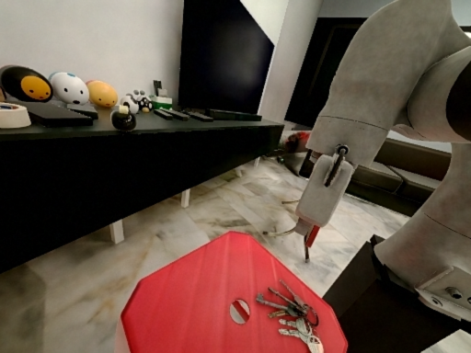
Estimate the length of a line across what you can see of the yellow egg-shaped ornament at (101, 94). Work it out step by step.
Real size ≈ 10.0 cm
Edges: (96, 104), (107, 83)
Size in the image = sqrt((107 - 96)^2 + (104 - 83)^2) = 24 px
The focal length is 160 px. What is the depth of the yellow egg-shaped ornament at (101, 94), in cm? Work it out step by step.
Distance from the camera = focal length * real size / size in the image = 160 * 10.0 / 24 = 66.7 cm
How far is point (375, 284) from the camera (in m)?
0.36
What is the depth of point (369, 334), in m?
0.40
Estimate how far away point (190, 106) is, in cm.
108.2
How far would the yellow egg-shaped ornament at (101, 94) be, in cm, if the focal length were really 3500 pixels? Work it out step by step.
Distance from the camera = focal length * real size / size in the image = 3500 * 10.0 / 24 = 1458.3 cm
